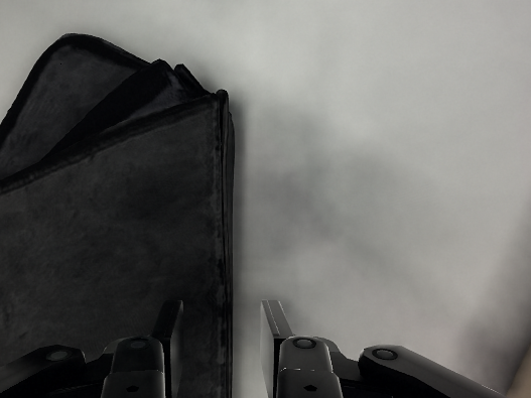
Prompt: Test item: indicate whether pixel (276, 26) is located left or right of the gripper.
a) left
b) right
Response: b) right

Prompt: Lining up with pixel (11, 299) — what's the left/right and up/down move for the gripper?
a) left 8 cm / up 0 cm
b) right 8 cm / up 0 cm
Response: a) left 8 cm / up 0 cm

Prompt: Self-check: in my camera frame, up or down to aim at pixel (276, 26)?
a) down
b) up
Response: b) up

